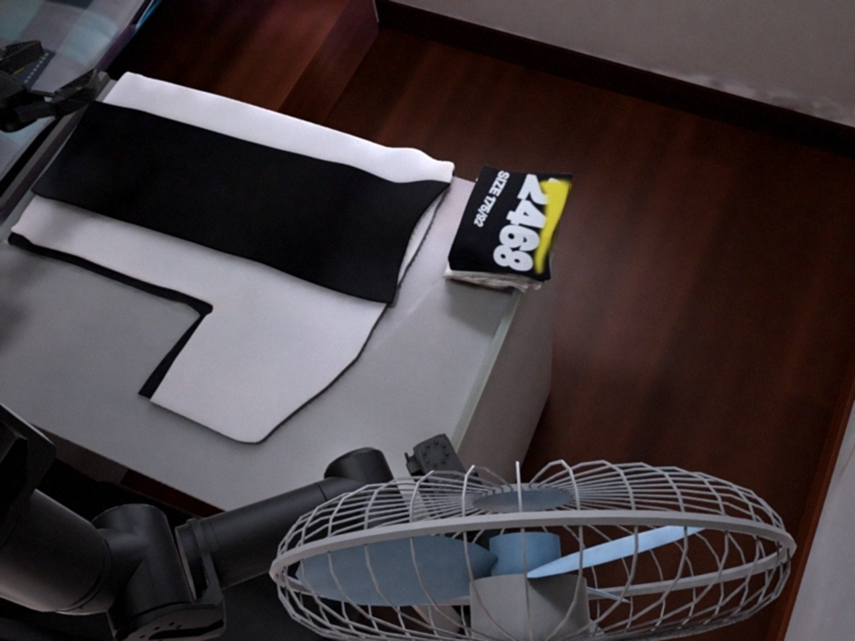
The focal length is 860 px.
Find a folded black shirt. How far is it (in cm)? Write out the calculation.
Pixel: (502, 222)
Edges: (463, 211), (554, 230)
Apparent span = √((554 − 463)² + (230 − 211)²) = 93 px
Real span ≈ 13.4 cm
Distance = focal length × real span / apparent span = 860 × 13.4 / 93 = 123.9 cm
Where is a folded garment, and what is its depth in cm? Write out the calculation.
Pixel: (494, 282)
Edges: (465, 277), (528, 287)
Apparent span = √((528 − 465)² + (287 − 277)²) = 64 px
Real span ≈ 9.2 cm
Distance = focal length × real span / apparent span = 860 × 9.2 / 64 = 123.6 cm
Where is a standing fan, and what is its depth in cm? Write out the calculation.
Pixel: (552, 607)
Edges: (277, 550), (794, 550)
Apparent span = 794 − 277 = 517 px
Real span ≈ 36.2 cm
Distance = focal length × real span / apparent span = 860 × 36.2 / 517 = 60.2 cm
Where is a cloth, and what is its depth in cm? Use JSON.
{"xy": [153, 386], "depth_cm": 119.9}
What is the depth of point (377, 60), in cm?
238.7
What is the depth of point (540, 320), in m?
1.429
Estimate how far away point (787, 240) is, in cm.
200.3
